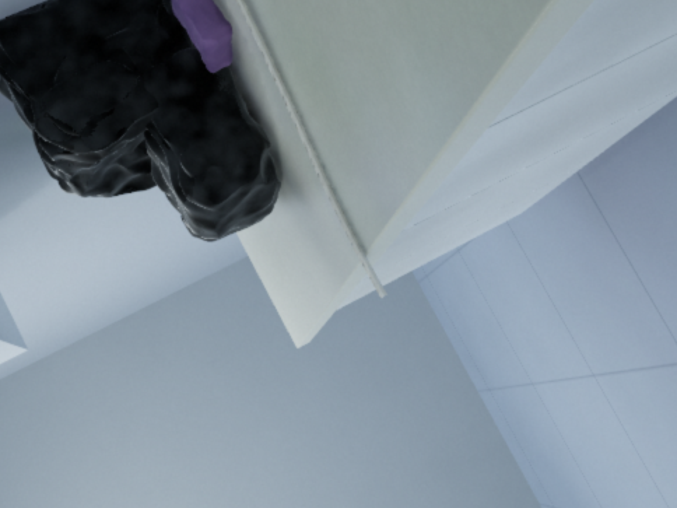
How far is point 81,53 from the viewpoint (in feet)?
3.964

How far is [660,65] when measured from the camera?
110.4 cm

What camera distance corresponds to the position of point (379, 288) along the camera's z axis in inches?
40.49

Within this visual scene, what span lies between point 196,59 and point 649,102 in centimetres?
77.4

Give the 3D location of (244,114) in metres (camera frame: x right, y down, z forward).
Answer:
(-0.134, -0.200, 1.221)

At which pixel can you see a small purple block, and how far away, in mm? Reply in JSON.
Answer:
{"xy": [188, 9], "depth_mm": 1127}

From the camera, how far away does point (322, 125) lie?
936mm

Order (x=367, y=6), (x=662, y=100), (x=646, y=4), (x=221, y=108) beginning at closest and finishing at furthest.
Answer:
(x=367, y=6), (x=646, y=4), (x=221, y=108), (x=662, y=100)

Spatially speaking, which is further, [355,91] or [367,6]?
[355,91]

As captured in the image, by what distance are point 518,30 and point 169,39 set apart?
0.861 meters

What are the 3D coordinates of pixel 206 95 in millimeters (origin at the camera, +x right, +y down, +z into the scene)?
(-186, -223, 1210)

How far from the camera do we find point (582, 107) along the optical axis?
1.102 meters

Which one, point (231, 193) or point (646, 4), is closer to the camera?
point (646, 4)

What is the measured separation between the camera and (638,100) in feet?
4.387

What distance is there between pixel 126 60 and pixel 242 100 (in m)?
0.172

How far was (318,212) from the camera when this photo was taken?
118.2 centimetres

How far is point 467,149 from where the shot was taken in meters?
0.683

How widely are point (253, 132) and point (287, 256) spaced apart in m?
0.502

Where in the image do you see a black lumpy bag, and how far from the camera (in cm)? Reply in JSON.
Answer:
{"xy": [84, 129], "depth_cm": 118.5}
